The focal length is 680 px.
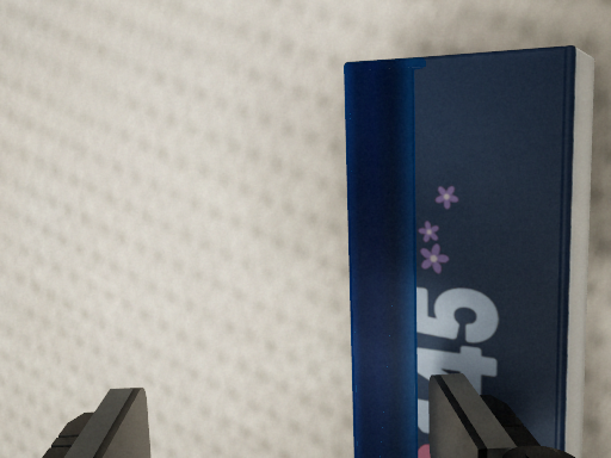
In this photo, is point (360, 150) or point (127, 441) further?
point (360, 150)

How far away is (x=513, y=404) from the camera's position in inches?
5.89

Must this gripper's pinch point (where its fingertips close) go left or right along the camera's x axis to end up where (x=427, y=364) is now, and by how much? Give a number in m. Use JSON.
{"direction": "right", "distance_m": 0.032}

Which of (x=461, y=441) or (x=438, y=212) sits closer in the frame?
(x=461, y=441)

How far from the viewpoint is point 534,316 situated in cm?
14.4

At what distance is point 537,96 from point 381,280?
0.053m

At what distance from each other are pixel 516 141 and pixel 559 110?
10 mm

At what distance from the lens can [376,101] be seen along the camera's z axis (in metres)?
0.152

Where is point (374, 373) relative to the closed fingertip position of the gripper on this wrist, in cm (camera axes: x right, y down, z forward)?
(2.0, -0.8, 1.4)

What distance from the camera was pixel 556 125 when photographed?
0.136 meters

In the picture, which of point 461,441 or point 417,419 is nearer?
point 461,441

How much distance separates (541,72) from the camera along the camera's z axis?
0.136 m

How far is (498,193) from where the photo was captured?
0.472ft

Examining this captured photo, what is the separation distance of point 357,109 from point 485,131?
0.029m

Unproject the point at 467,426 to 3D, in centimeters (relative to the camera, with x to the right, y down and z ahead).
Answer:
(2.9, 3.5, 12.2)

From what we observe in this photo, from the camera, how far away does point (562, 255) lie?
140mm

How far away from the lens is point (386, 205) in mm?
155

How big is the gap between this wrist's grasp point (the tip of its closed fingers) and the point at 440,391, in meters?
0.034

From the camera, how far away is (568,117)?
0.135 metres

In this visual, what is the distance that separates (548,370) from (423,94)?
65 mm

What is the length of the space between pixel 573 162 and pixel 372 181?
4.3 centimetres

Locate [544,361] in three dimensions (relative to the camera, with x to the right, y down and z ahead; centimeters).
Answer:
(5.1, 2.8, 14.5)

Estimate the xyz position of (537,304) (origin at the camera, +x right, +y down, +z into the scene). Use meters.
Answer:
(0.049, 0.016, 0.144)
